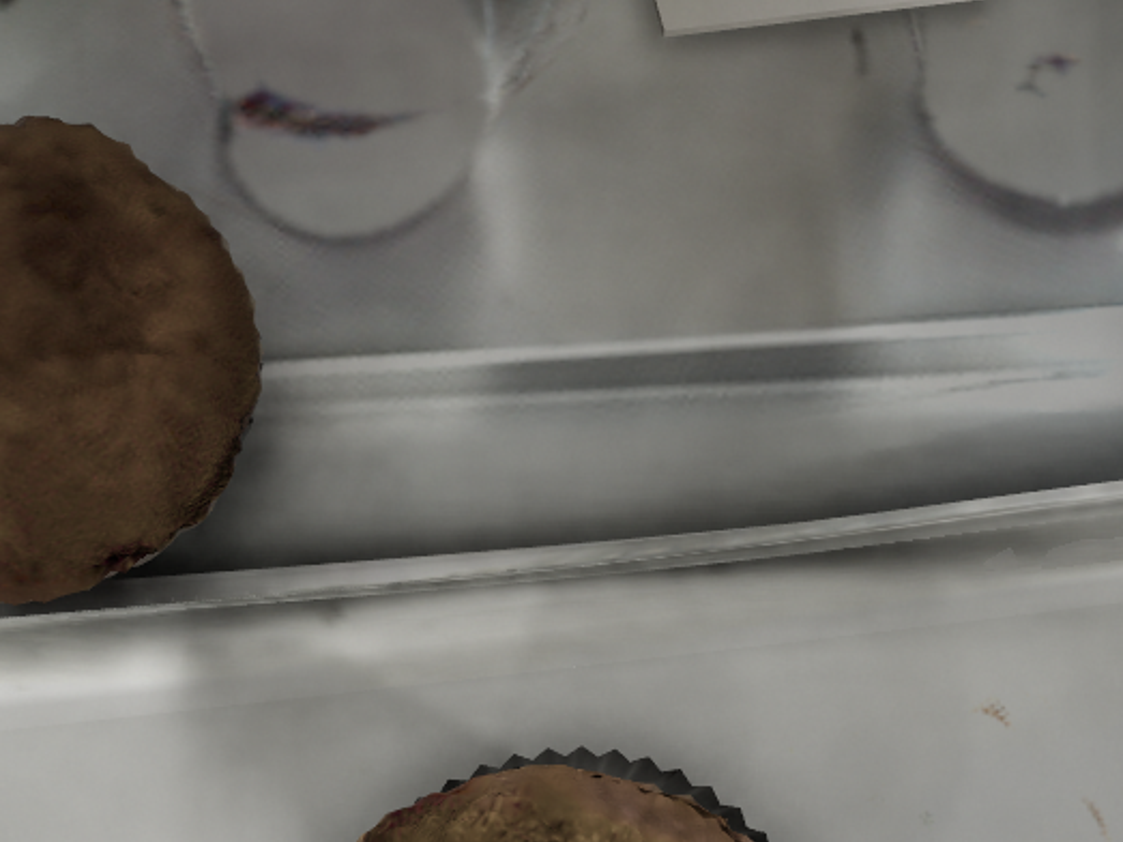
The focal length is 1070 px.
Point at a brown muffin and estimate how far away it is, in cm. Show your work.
Pixel: (121, 318)
Endpoints: (54, 118), (54, 599)
Apparent span = 599 − 118 = 481 px
Physical span ≈ 7.2 cm
Distance from the camera = focal length × physical span ÷ apparent span = 1070 × 7.2 ÷ 481 = 16.0 cm
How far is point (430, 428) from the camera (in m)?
0.196
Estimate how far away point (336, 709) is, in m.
0.180
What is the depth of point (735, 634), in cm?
18.3
